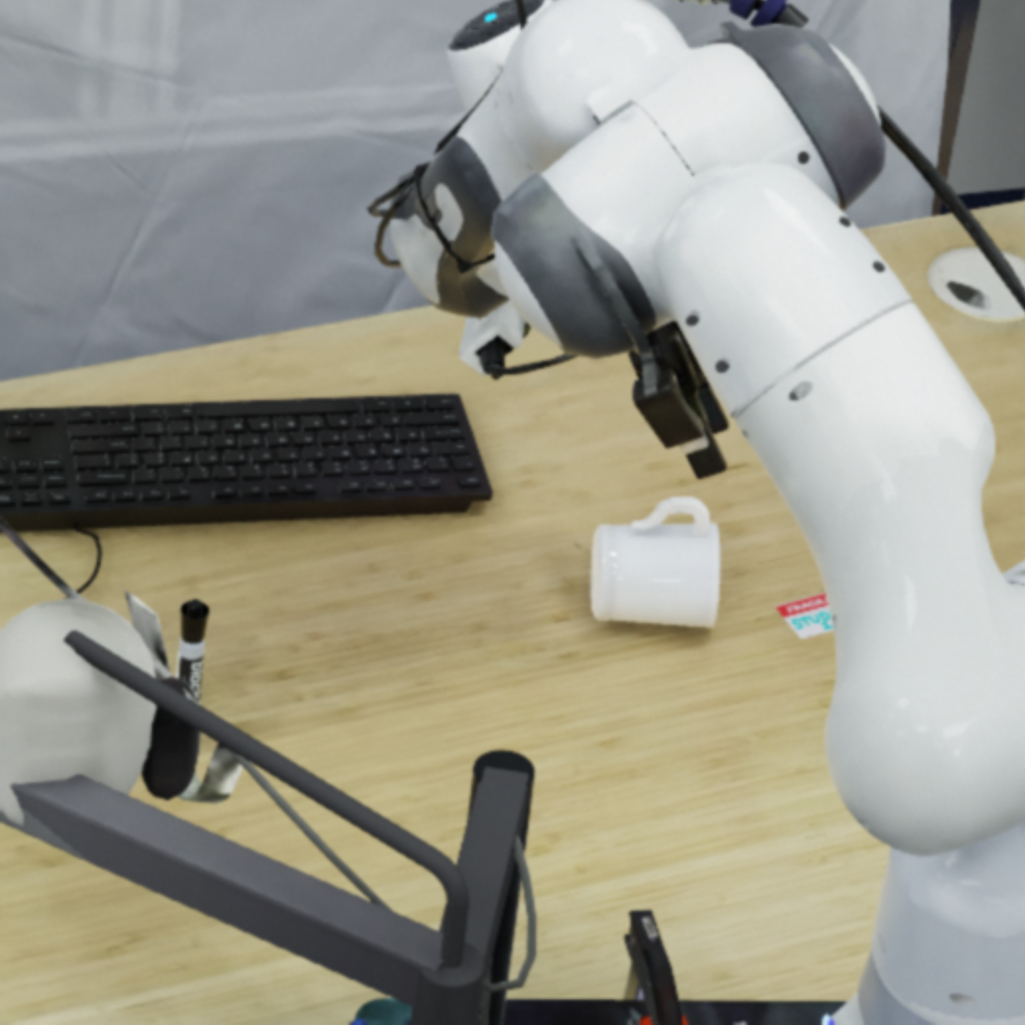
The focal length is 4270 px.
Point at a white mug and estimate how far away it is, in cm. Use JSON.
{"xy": [683, 578], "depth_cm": 292.0}
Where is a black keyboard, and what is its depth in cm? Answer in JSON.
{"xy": [125, 483], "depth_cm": 296.8}
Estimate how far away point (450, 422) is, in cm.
307.8
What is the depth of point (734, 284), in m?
2.125
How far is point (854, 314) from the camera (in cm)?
212.2
